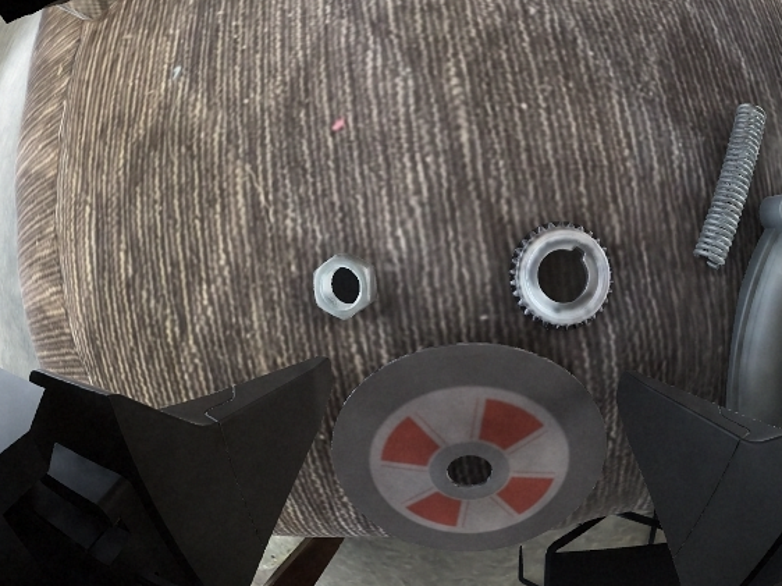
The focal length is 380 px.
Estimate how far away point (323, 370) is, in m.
0.100
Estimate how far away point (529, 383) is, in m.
0.112
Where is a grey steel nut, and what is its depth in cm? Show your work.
Position in the image: (347, 283)
Endpoints: (317, 304), (372, 265)
Span in pixels = √((372 - 317)² + (304 - 265)²) = 67 px
True span ≈ 2.2 cm
Distance = focal length · true span / span in pixels = 380 · 2.2 / 67 = 12.5 cm
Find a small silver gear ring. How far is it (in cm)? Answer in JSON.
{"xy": [571, 273], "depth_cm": 11.5}
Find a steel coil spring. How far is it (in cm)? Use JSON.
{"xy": [747, 138], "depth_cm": 9.4}
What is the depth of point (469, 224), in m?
0.117
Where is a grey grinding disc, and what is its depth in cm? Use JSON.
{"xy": [490, 402], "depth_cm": 11.4}
